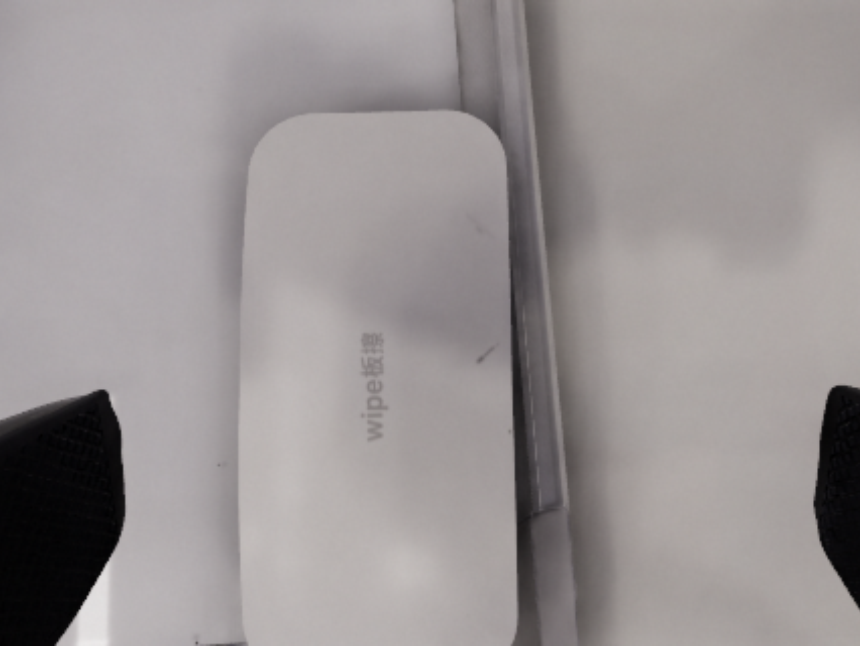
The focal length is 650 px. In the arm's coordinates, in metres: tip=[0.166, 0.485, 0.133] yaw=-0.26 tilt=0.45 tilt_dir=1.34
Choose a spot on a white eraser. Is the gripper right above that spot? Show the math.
White eraser: pixel (396, 358)
Spot straight below the gripper: (480, 427)
Offset right in the picture ≈ -0.018 m
Offset up in the picture ≈ 0.015 m
Picture right, in the arm's axes = (cos(yaw), sin(yaw)) = (cos(-0.26), sin(-0.26)) = (0.966, -0.257)
Picture up, in the arm's axes = (-sin(yaw), cos(yaw)) = (0.257, 0.966)
Move = offset right × picture right + offset up × picture up = -0.018 × (0.966, -0.257) + 0.015 × (0.257, 0.966) = (-0.014, 0.019) m
New position = tip + move = (0.166, 0.485) + (-0.014, 0.019) = (0.152, 0.504) m
Distance to move = √((-0.014)² + 0.019²) = 0.024 m
Lined up (within 0.02 m)? 0.024 ≥ 0.02, so no
